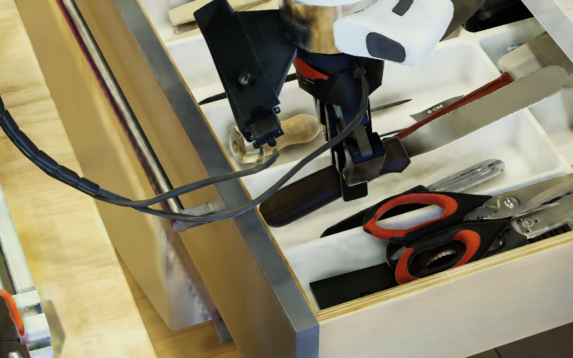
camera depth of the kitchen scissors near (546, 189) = 5 feet
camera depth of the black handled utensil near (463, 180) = 5 feet
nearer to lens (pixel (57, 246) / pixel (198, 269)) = Pixel (57, 246)
